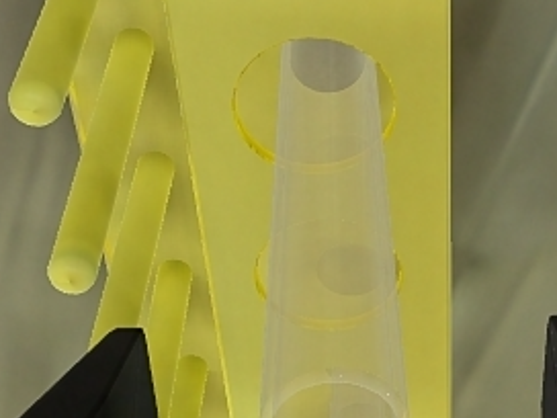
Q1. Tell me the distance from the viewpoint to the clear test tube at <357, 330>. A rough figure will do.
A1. 0.11 m.

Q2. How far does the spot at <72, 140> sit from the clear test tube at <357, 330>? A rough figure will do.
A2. 0.18 m.

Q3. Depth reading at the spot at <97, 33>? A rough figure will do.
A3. 0.25 m.

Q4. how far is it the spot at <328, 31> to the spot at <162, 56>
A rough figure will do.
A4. 0.10 m.

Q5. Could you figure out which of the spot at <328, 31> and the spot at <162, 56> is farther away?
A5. The spot at <162, 56>.

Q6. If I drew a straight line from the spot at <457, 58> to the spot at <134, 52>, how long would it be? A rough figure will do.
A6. 0.07 m.

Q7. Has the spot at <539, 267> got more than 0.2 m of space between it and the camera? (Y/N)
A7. Y.

